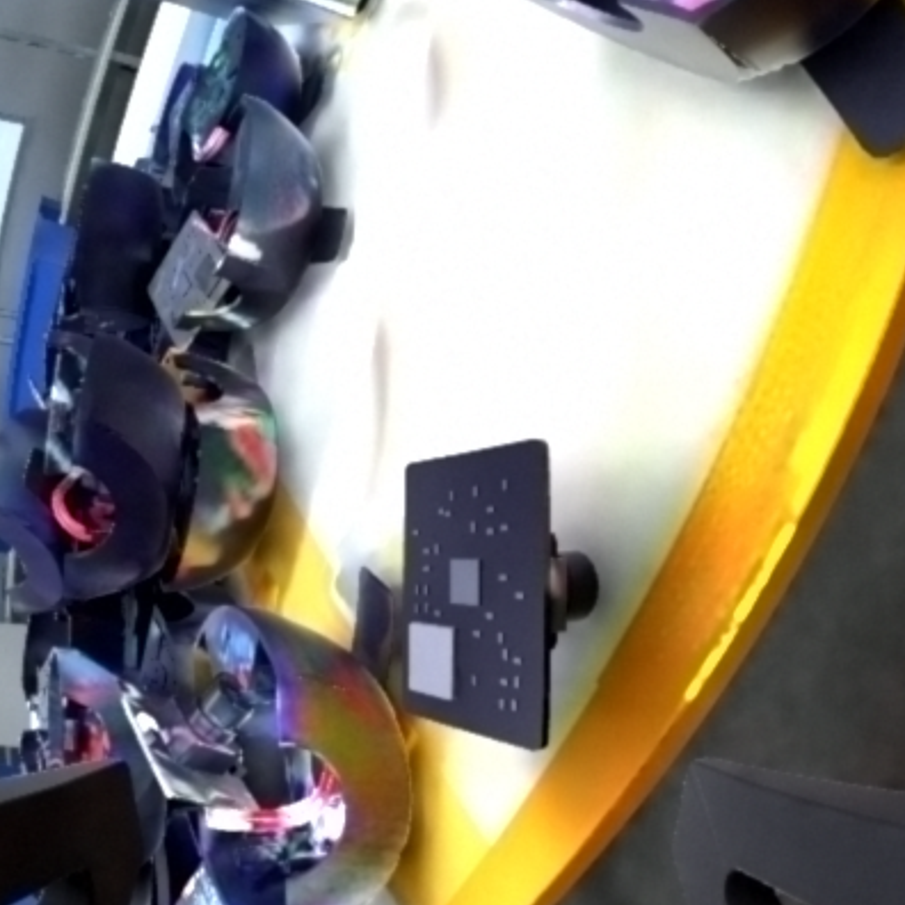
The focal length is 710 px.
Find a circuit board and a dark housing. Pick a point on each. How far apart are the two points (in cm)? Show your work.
Circuit board: pixel (460, 561), depth ≈ 12.3 cm
Dark housing: pixel (266, 862), depth ≈ 18.9 cm
Offset in the image plane ≈ 13.9 cm
Depth offset = 18.9 − 12.3 = 6.6 cm
Total distance = √(offset in the image plane² + depth offset²) = √(13.9² + 6.6²) = 15.4 cm
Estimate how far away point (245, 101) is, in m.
0.27
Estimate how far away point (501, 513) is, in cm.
11.7
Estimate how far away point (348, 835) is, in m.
0.15
